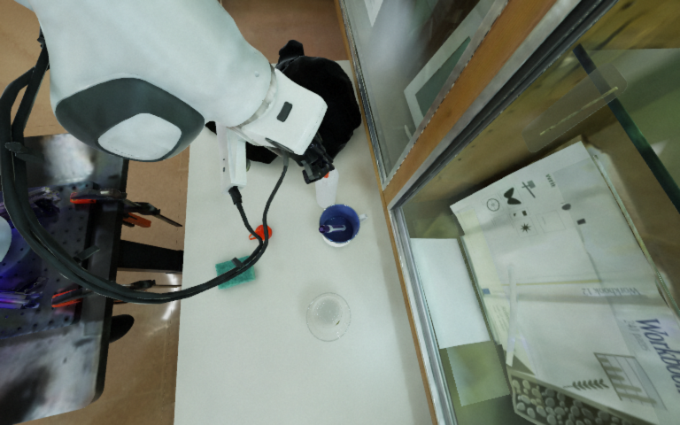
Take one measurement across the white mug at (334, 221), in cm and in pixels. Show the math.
Actual size ≈ 9.7 cm
Opposite edges: (321, 213), (356, 235)
Size in the image = √((356 - 321)² + (235 - 213)²) = 41 px
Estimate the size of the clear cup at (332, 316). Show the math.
Actual size ≈ 9.6 cm
Opposite edges: (306, 316), (351, 316)
Size in the image = 351 - 306 = 45 px
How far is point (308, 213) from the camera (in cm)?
59.4
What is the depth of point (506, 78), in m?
0.177
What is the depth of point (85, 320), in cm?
41.8
